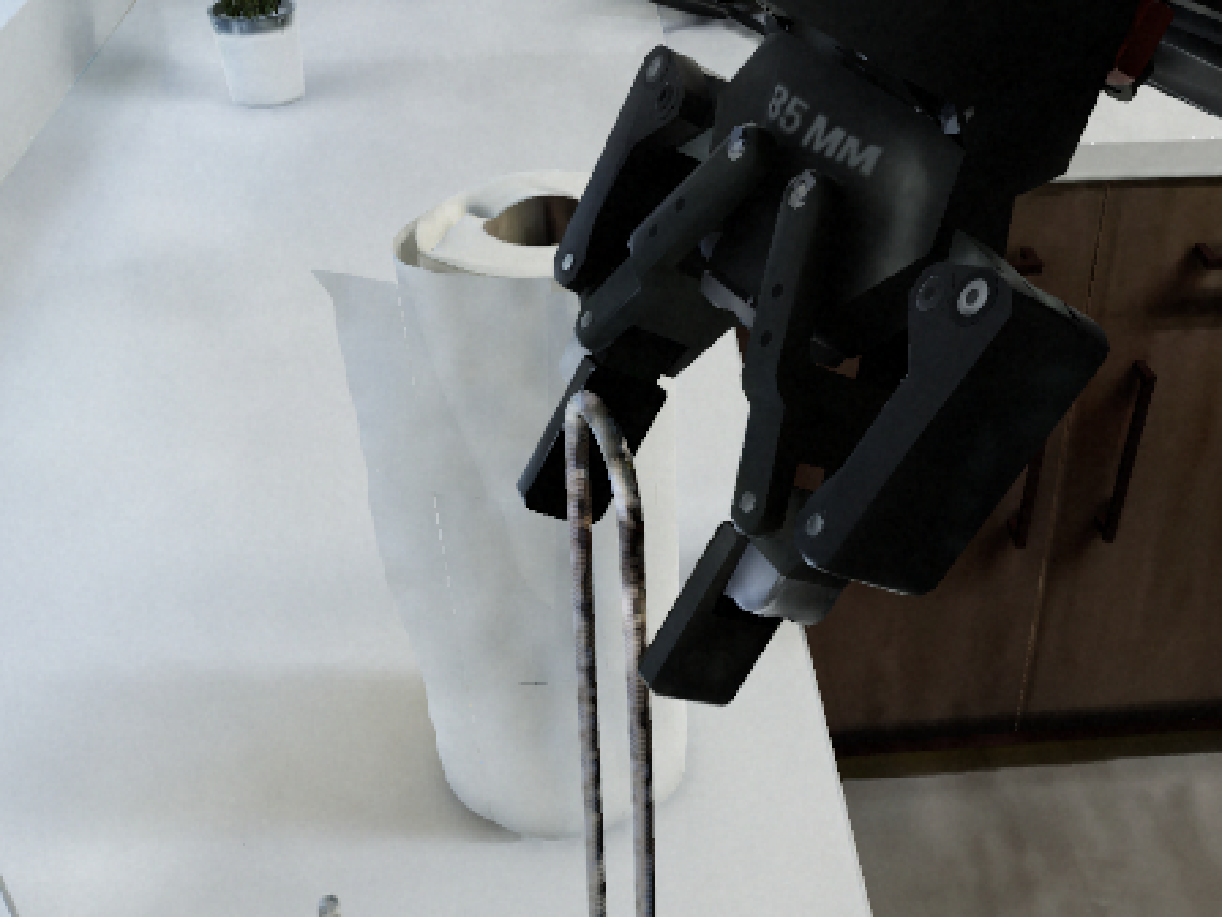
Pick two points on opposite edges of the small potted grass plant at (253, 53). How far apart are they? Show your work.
Actual span ≈ 7.1 cm
Edge pixels: (221, 56), (299, 49)
Span in the image = √((299 − 221)² + (56 − 49)²) = 78 px
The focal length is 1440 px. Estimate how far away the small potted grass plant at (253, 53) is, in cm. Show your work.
Distance from the camera = focal length × actual span ÷ span in the image = 1440 × 7.1 ÷ 78 = 131.1 cm
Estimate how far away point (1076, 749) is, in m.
1.905
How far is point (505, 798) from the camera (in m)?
0.643
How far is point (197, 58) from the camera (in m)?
1.484
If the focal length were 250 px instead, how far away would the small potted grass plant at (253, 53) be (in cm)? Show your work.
Distance from the camera = focal length × actual span ÷ span in the image = 250 × 7.1 ÷ 78 = 22.8 cm
